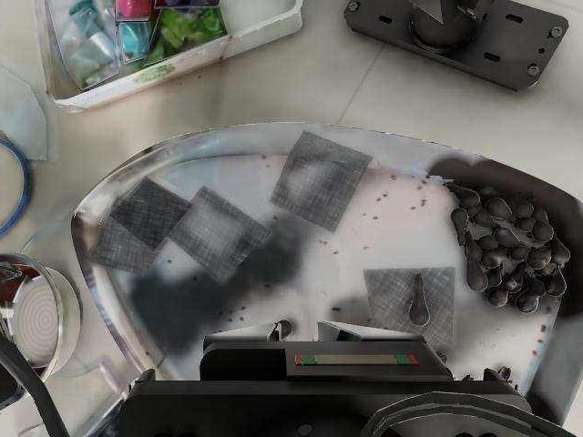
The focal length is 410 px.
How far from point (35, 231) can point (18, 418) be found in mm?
246

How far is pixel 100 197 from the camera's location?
32.4 centimetres

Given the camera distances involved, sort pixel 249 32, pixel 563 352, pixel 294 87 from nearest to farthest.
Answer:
1. pixel 563 352
2. pixel 249 32
3. pixel 294 87

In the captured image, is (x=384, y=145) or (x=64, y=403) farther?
(x=64, y=403)

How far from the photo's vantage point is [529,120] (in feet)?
1.31

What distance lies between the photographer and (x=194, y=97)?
50.3 cm

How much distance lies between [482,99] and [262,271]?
0.29 meters

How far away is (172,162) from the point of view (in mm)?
318

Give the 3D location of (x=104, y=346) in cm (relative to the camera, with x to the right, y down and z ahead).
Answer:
(-23.2, 15.9, 49.9)

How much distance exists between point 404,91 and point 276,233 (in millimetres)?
242

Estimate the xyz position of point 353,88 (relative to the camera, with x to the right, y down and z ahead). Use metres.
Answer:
(0.067, -0.141, 0.449)

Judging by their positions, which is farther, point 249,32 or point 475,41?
point 249,32

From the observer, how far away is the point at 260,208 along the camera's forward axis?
0.29 m

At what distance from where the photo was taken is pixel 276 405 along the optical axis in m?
0.10

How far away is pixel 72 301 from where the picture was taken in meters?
0.49

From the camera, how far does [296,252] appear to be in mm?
282

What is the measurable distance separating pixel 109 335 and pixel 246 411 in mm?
462
